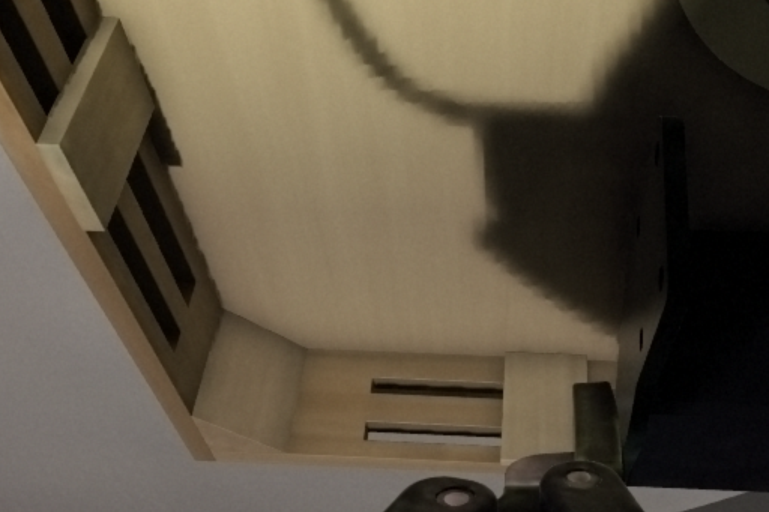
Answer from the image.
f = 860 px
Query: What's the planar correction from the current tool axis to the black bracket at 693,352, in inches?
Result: 0.5in to the right; 0.9in down
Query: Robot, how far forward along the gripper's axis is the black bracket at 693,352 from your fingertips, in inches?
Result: 3.9in
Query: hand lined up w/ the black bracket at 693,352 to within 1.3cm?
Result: No
